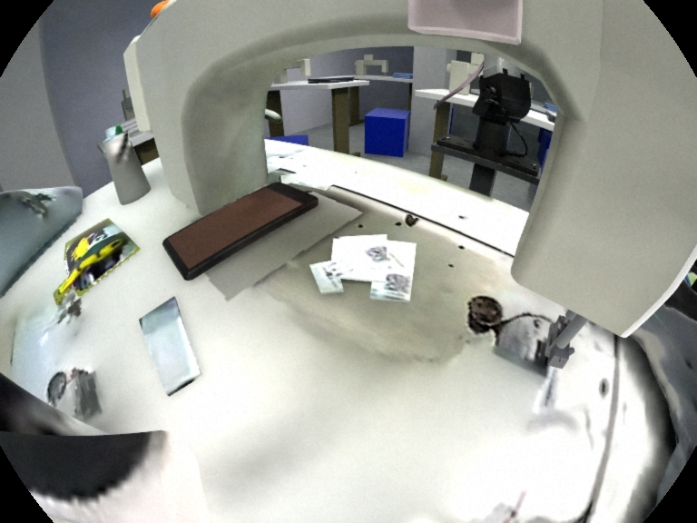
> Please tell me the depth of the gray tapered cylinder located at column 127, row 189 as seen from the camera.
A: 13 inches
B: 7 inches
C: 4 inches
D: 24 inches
A
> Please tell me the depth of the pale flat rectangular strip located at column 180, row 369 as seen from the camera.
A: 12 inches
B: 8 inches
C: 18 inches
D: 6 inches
D
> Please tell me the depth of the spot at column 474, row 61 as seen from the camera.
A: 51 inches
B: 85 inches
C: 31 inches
A
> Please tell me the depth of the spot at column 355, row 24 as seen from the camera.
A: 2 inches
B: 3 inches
B
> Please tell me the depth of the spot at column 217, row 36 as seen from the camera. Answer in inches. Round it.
5 inches
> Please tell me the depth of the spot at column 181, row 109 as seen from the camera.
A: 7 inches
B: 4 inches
A
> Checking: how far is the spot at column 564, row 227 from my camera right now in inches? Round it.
3 inches
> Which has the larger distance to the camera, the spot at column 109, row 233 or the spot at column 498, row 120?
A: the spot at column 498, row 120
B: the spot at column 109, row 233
A
